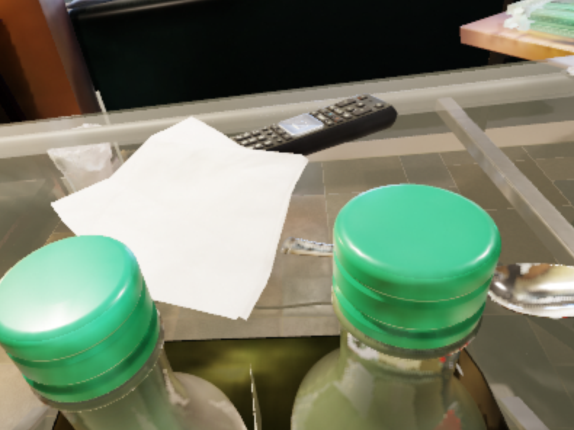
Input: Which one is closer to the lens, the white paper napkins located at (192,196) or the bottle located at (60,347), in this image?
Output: the bottle
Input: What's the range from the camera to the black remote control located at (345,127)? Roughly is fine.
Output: 0.42 meters
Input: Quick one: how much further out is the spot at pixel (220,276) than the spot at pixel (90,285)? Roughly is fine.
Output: 0.23 meters
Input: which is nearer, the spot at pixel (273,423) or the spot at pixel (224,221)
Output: the spot at pixel (273,423)
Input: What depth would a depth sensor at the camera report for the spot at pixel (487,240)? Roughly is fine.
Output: 0.07 meters
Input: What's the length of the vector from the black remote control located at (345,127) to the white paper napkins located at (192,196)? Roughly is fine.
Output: 0.16 meters
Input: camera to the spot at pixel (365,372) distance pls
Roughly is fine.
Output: 0.09 meters
